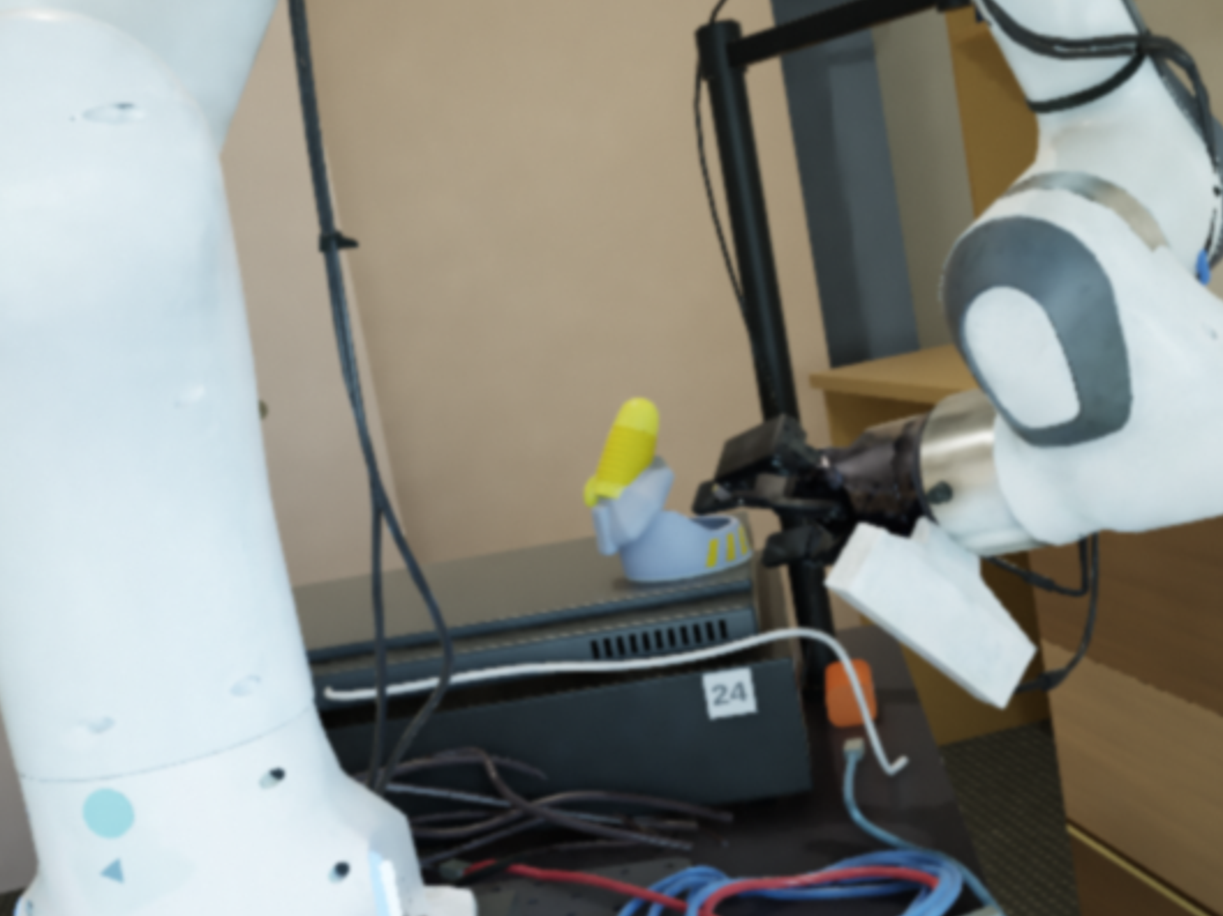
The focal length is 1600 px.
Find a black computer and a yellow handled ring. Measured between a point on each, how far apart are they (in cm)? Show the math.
Black computer: at (616, 616), depth ≈ 101.2 cm
Yellow handled ring: at (627, 510), depth ≈ 102.8 cm
Offset across the image ≈ 6.8 cm
Depth offset = 102.8 - 101.2 = 1.6 cm
Total distance = √(offset across the image² + depth offset²) = √(6.8² + 1.6²) = 7.0 cm
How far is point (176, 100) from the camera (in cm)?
46.7
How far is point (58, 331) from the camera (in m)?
0.466
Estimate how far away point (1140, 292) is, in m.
0.695
